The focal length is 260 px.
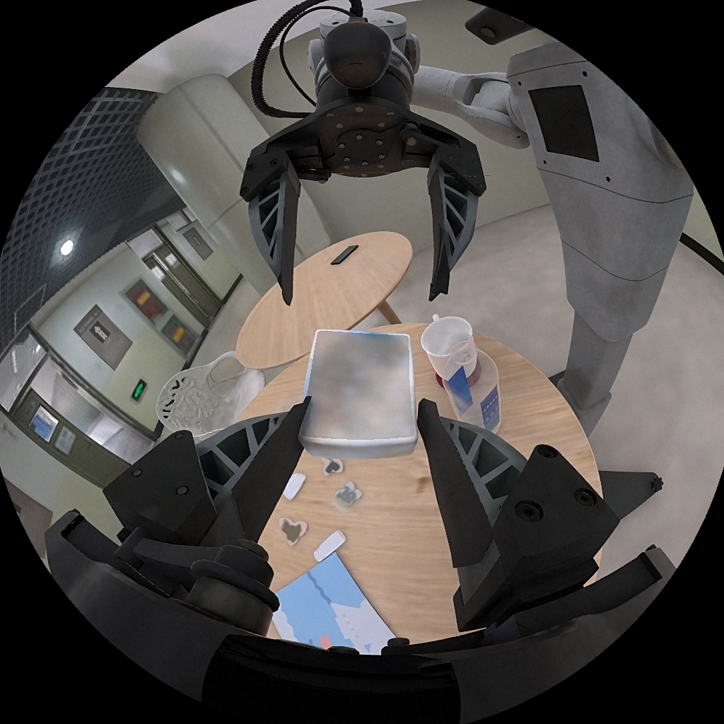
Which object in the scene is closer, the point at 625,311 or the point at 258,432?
the point at 258,432

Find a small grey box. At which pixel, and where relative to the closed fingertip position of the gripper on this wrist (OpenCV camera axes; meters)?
[351, 399], offset (-0.005, -0.004, -0.010)

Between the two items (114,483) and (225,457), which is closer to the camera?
(114,483)

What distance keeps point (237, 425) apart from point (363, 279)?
0.923 meters

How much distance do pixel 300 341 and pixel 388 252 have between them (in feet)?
1.702

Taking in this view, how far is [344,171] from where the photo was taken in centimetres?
15.6

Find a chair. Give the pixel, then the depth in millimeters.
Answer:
[243, 391], 1562 millimeters

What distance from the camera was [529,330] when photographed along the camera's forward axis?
1341 millimetres

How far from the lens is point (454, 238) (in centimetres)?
11.8

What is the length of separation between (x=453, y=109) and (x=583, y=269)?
1.109 feet

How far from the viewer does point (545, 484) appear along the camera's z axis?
0.041m

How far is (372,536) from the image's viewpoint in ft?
1.185

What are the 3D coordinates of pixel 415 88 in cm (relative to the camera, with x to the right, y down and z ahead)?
(9.2, -46.9, 26.0)

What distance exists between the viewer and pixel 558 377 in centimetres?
103.7

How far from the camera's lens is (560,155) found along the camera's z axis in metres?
0.168

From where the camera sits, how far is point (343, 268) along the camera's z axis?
1.104 metres

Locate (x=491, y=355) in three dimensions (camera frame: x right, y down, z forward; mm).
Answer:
(259, -14, 478)

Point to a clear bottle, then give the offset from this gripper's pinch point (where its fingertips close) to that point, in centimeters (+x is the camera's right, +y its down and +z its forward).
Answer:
(477, 375), offset (12.5, -0.7, 13.9)

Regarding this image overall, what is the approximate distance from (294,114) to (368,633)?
23.95 inches

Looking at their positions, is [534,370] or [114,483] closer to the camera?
[114,483]
